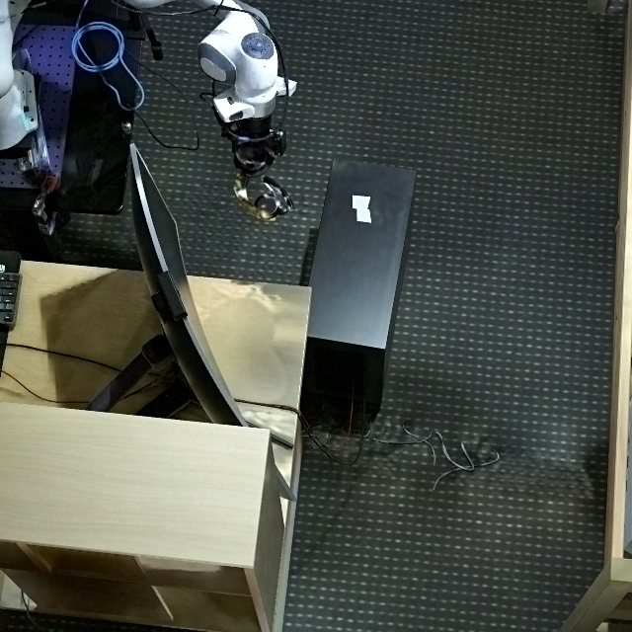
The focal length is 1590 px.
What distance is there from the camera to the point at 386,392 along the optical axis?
4.44m

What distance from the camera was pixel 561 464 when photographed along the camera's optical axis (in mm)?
4355

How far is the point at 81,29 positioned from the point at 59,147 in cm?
33.2

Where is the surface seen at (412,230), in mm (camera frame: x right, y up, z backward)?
(280, 248, -4616)

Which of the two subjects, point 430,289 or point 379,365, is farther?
point 430,289

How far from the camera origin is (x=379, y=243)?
4099 mm

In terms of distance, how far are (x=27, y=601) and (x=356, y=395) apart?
48.94 inches

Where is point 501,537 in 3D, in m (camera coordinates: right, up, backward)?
(0.499, -0.598, -4.284)

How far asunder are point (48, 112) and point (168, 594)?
1.26m

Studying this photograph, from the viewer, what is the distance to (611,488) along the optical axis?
3429mm

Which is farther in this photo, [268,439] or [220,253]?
[220,253]

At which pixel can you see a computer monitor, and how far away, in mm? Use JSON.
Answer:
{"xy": [158, 354], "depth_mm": 3279}

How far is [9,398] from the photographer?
11.978 feet

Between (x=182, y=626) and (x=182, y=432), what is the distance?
77.4cm

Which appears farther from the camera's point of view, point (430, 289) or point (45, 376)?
point (430, 289)

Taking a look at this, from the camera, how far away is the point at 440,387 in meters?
4.44

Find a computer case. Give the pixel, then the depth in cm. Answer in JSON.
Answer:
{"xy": [361, 211], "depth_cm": 413.2}

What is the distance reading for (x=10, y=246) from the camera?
15.154 ft

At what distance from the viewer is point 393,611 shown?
13.835ft
